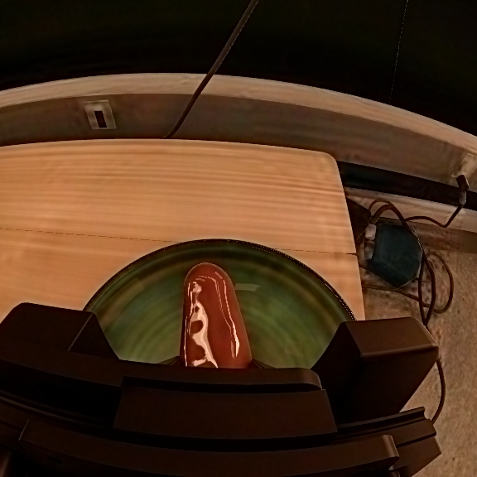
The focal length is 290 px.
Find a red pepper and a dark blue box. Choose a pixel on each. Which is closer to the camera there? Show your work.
Red pepper: pixel (206, 325), depth ≈ 14.0 cm
Dark blue box: pixel (401, 245), depth ≈ 71.2 cm
Comparison: 14.0 < 71.2
Answer: red pepper
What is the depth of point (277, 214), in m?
0.276
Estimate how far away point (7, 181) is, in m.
0.296
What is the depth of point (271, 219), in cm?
27.4
